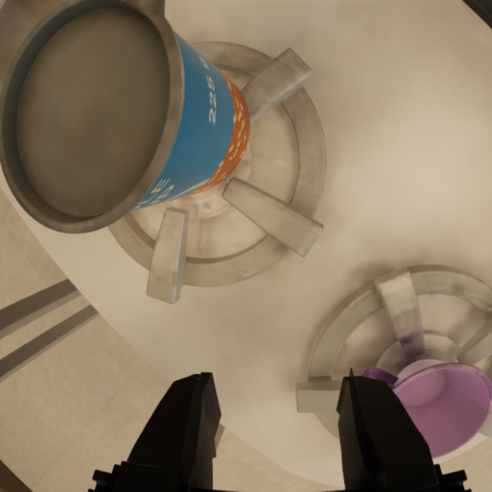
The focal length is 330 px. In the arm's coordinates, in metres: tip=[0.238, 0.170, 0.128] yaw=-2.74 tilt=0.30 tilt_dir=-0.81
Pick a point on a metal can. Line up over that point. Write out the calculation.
Metal can: pixel (118, 76)
Spot straight below the gripper: (295, 306)
Offset right in the picture ≈ -0.038 m
Offset up in the picture ≈ 0.095 m
Picture right, in the arm's axes = (cos(yaw), sin(yaw)) = (cos(-2.74), sin(-2.74)) = (-0.920, -0.391)
Picture up, in the arm's axes = (-sin(yaw), cos(yaw)) = (0.391, -0.920)
Move = offset right × picture right + offset up × picture up = -0.038 × (-0.920, -0.391) + 0.095 × (0.391, -0.920) = (0.072, -0.073) m
Target = tip + move = (0.238, 0.170) + (0.072, -0.073) = (0.310, 0.097) m
Distance to move = √(0.072² + (-0.073)²) = 0.103 m
Lined up already (within 0.02 m)? 0.103 ≥ 0.02, so no
